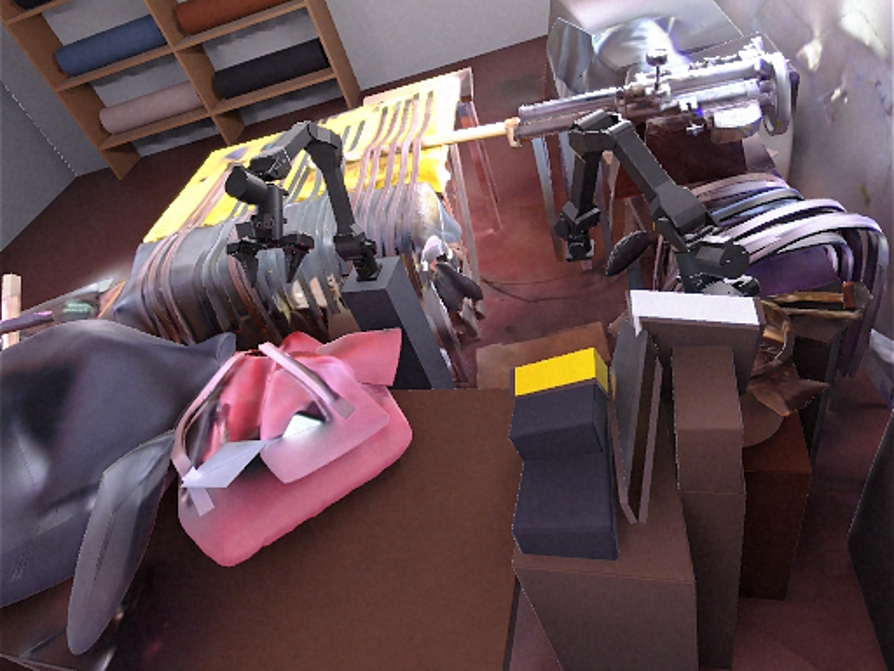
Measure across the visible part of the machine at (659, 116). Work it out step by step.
Actual size: about 69.8 cm
Endpoints: (505, 131), (790, 105)
Apparent size = sqrt((790 - 505)^2 + (131 - 105)^2) = 286 px
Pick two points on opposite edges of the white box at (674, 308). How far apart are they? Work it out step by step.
Actual size: about 17.8 cm
Endpoints: (632, 312), (753, 302)
Apparent size = sqrt((753 - 632)^2 + (312 - 302)^2) = 121 px
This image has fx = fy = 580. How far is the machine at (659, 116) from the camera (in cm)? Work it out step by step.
Distance from the camera = focal length * actual size / apparent size = 580 * 69.8 / 286 = 141.6 cm
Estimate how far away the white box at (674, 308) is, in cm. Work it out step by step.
Distance from the camera = focal length * actual size / apparent size = 580 * 17.8 / 121 = 85.3 cm
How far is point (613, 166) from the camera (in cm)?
168.5
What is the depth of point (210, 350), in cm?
148.1
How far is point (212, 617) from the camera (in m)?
1.106
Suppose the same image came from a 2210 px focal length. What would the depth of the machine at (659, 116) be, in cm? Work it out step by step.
Distance from the camera = focal length * actual size / apparent size = 2210 * 69.8 / 286 = 539.4 cm
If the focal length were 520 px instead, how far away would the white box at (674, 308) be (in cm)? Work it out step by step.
Distance from the camera = focal length * actual size / apparent size = 520 * 17.8 / 121 = 76.5 cm
